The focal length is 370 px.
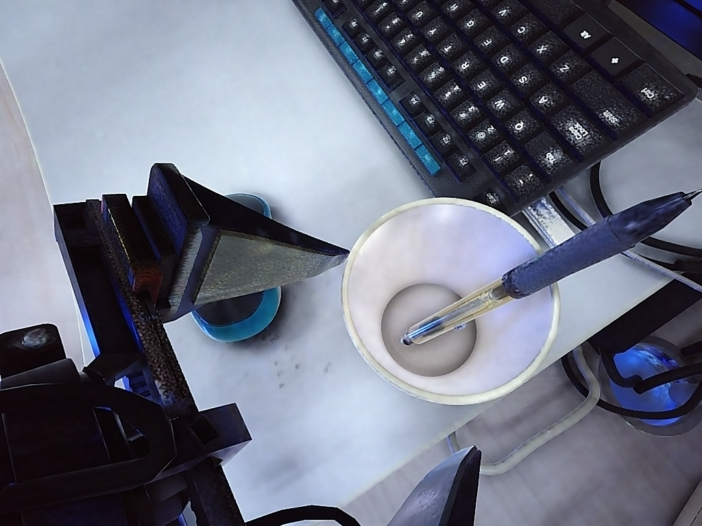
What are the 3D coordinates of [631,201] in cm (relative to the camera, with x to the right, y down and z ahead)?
(17.6, -3.8, 22.9)

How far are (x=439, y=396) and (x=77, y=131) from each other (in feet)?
1.119

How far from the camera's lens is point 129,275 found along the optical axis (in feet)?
0.342

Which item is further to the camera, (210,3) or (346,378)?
(210,3)

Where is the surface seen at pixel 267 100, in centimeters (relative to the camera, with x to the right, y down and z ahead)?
(-6.6, -12.8, 28.8)

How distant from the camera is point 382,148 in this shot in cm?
26.2

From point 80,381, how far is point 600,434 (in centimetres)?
28.5

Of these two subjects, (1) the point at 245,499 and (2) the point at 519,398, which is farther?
(2) the point at 519,398

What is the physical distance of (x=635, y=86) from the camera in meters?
0.194

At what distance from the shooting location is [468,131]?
0.749ft

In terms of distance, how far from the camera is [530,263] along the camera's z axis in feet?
0.408

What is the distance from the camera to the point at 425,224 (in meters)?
0.157

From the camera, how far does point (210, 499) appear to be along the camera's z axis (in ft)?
0.237

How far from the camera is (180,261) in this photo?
10.9 centimetres

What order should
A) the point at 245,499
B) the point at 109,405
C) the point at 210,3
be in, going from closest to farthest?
the point at 109,405
the point at 245,499
the point at 210,3

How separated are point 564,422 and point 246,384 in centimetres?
18.3

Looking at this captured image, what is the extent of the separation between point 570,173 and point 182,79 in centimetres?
30.0
